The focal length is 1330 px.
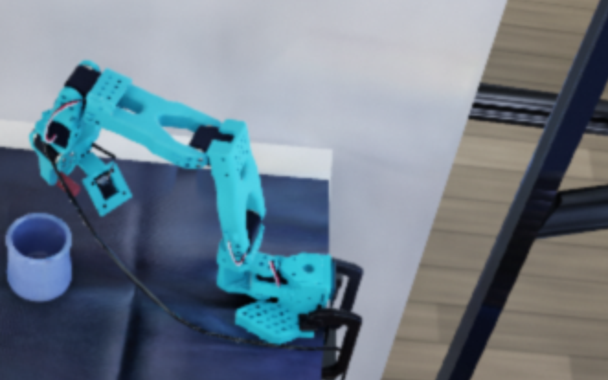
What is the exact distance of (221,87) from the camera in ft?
5.16

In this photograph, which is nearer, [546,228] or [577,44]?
[546,228]

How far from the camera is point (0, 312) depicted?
143.1cm

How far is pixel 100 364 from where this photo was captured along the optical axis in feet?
4.62

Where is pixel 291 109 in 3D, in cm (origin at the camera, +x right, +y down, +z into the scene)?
(-1.5, -9.6, 160.3)

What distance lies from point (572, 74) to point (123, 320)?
21.40 inches

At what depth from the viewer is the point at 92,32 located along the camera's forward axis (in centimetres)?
150.5

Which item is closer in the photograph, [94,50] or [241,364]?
[241,364]

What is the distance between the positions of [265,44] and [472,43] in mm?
236

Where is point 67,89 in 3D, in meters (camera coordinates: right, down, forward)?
(-0.229, -0.097, 1.302)

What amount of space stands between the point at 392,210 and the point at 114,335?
468mm

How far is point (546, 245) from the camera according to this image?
259.3 centimetres

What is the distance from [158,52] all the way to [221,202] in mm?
272

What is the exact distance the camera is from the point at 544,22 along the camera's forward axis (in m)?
3.02

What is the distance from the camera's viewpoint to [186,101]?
1.59m

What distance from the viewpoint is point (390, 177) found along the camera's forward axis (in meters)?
1.70

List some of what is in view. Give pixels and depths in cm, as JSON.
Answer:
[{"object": "blue pot", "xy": [32, 250], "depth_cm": 147.4}]

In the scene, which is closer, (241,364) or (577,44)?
(241,364)
